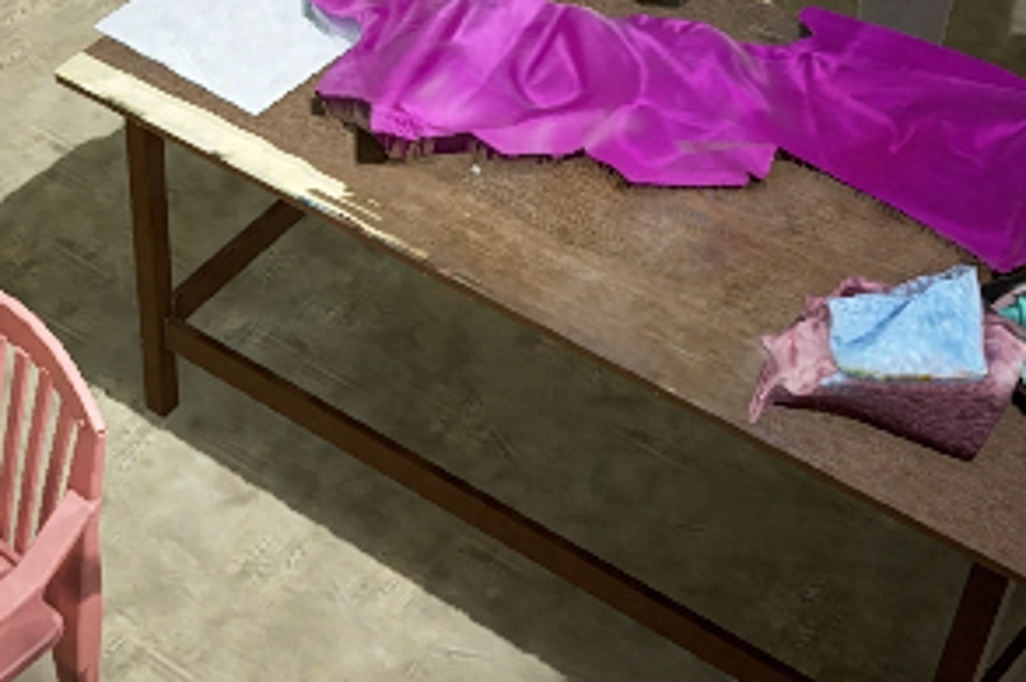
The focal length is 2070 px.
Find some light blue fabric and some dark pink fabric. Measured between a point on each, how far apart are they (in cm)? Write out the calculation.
Light blue fabric: at (922, 344), depth: about 260.1 cm
Dark pink fabric: at (968, 424), depth: about 259.6 cm
Difference across the image: about 11.5 cm
Depth difference = 260.1 - 259.6 = 0.5 cm
Straight-line distance = sqrt(difference across the image^2 + depth difference^2) = sqrt(11.5^2 + 0.5^2) = 11.5 cm
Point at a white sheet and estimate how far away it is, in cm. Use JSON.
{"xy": [190, 26], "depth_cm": 338.1}
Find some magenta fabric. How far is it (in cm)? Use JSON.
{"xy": [831, 110], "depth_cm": 314.8}
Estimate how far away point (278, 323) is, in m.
3.998
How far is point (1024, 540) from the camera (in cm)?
255.2
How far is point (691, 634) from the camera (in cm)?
315.5
